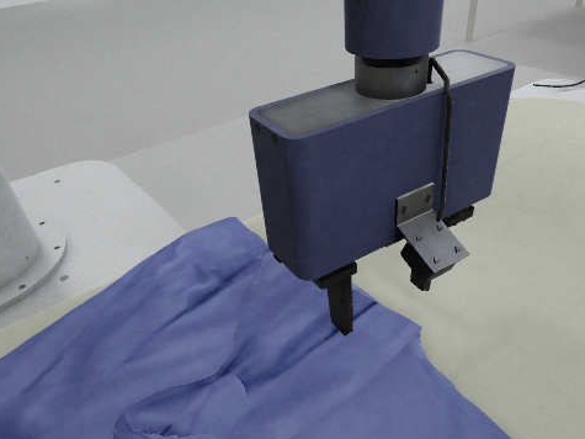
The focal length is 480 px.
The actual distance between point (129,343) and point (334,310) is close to 0.146 m.
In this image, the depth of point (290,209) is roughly 0.235 m.
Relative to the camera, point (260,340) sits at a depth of 0.328 m.
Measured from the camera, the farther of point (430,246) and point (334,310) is point (334,310).
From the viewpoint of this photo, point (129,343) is 0.338 m away.
